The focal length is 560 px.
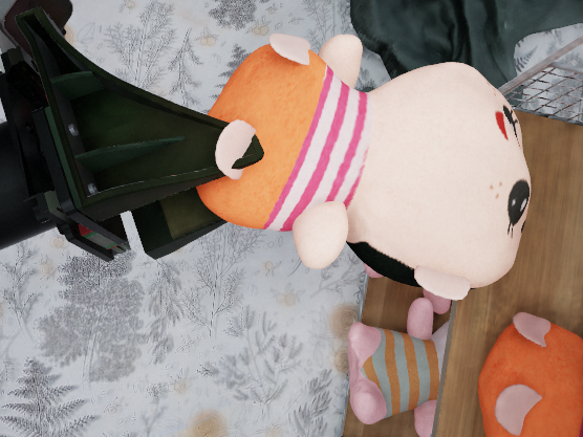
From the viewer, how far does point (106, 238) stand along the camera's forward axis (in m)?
0.268

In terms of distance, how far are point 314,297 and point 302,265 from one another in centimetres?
3.6

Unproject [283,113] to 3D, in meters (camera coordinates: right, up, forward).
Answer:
(-0.003, 0.046, 0.248)

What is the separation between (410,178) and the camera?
0.811ft

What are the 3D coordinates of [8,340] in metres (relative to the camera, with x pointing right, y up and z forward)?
(-0.286, -0.123, 0.569)

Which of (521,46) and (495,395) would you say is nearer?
(495,395)

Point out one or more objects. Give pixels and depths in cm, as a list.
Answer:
- stuffed toy (447, 131): 24.4 cm

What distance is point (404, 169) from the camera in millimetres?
247

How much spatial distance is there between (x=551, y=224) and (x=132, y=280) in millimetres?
405

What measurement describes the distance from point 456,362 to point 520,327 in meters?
0.056

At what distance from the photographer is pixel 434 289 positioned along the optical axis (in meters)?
0.256

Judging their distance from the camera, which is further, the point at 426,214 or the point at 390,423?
the point at 390,423

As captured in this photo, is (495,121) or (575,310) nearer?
(495,121)

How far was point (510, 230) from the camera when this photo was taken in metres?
0.262

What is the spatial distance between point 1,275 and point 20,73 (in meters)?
0.371

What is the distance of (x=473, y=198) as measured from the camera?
0.817 feet

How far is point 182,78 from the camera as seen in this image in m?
0.612

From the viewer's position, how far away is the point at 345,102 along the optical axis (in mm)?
249
